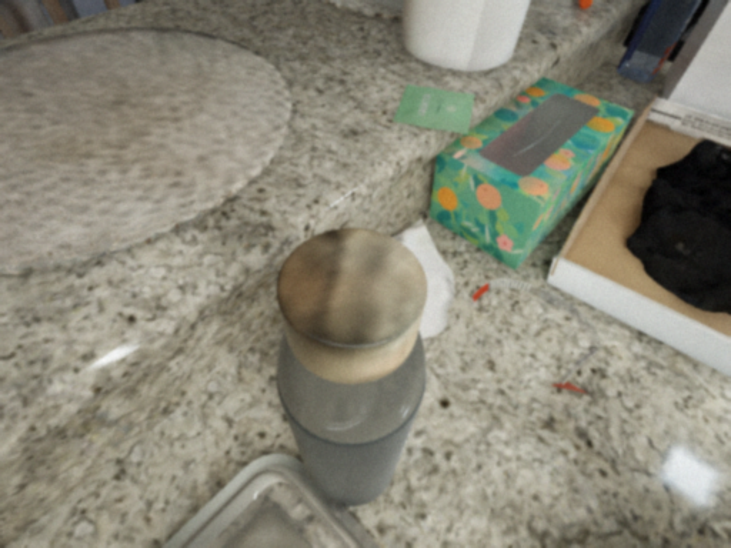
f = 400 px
Prompt: Check whether the round woven placemat at [79, 164] lies at a greater depth than the green floral tissue box at [533, 166]. Return JSON.
Response: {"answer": false}

Prompt: Which one is farther, camera-wise: the point at [129, 277] or the green flat packet at [453, 107]? Return JSON.
Response: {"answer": "green flat packet at [453, 107]"}

Prompt: For this image, determine the depth of the point at [718, 491]. In cm, please. Return JSON.
Response: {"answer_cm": 30.8}

Prompt: Tell me which of the point at [718, 54] and the point at [160, 468] sits nearer to the lens. Return JSON.
Response: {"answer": "point at [160, 468]"}

Prompt: What depth does the camera see the point at [254, 361] at in cm? Return JSON.
Response: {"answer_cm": 36.3}

Prompt: Work out how far the green floral tissue box at [533, 166] is from the green flat packet at [453, 107]. In cm, please. Return JSON.
Response: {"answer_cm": 10.0}

Prompt: What is the distance between the camera and the point at [497, 40] in cm? Return JSON.
Response: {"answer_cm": 44.3}

Prompt: Let me know the depth of the point at [96, 47]. In cm, please. Return JSON.
Response: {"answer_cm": 46.7}

